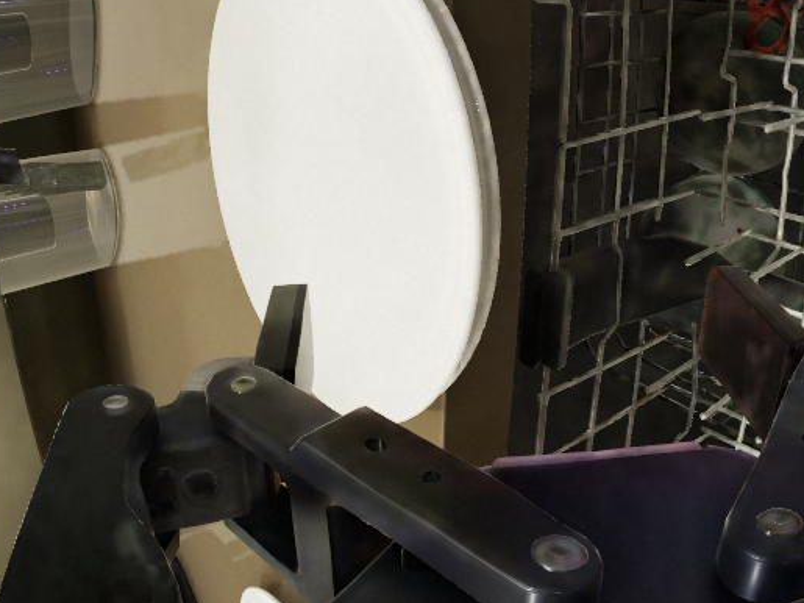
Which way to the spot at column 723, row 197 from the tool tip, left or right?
right
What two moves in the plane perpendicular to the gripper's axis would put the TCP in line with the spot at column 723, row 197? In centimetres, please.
right by 23.2 centimetres; down by 8.1 centimetres
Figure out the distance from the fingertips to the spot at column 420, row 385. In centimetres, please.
about 10.0 centimetres
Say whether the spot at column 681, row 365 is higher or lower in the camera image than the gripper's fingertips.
lower
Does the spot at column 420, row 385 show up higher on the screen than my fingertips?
no
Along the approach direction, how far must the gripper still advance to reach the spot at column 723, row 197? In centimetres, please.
about 33.4 centimetres
